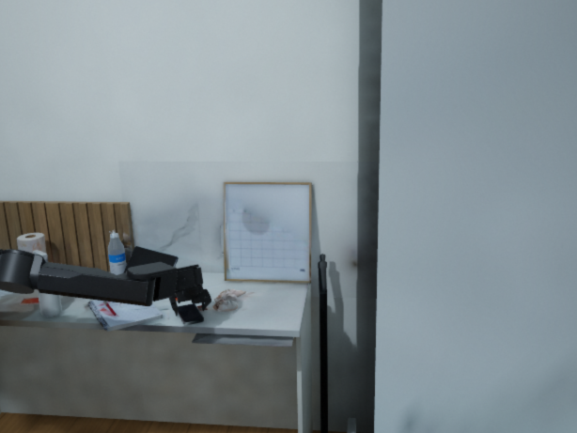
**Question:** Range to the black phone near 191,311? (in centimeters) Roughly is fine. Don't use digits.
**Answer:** Two hundred twenty-seven centimetres

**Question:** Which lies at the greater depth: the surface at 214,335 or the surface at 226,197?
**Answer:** The surface at 226,197

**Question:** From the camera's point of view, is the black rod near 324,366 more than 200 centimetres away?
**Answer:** Yes

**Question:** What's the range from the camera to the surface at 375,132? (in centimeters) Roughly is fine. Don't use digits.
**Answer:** Two hundred forty-one centimetres

